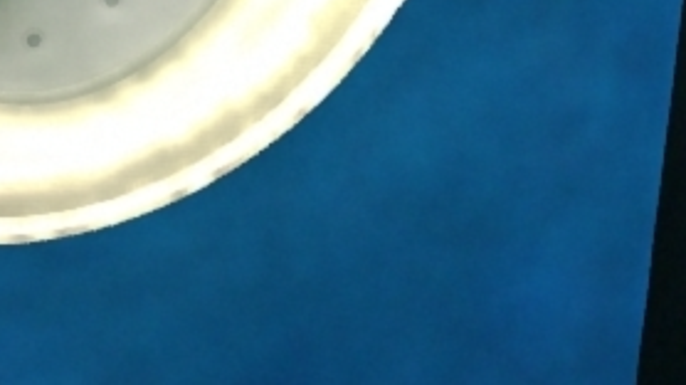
Depth of the spot at pixel (319, 38) from the viewer? Use a full sentence. From the lens, the spot at pixel (319, 38) is about 17 centimeters away.
please estimate depth for the spot at pixel (457, 361)
Use a full sentence. In camera coordinates, the spot at pixel (457, 361) has a depth of 21 centimeters.
Guess how far the spot at pixel (573, 176) is from the lens. Use a full sentence. The spot at pixel (573, 176) has a depth from the camera of 22 centimeters.
please estimate depth for the spot at pixel (378, 188)
Use a full sentence. Seen from the camera, the spot at pixel (378, 188) lies at a depth of 21 centimeters.
How far is the spot at pixel (331, 282) from where the picture was taken? Use a full sentence. The spot at pixel (331, 282) sits 21 centimeters from the camera.
What's the z-distance of the spot at pixel (581, 99) from the camera? Use a full sentence. The distance between the camera and the spot at pixel (581, 99) comes out to 22 centimeters.
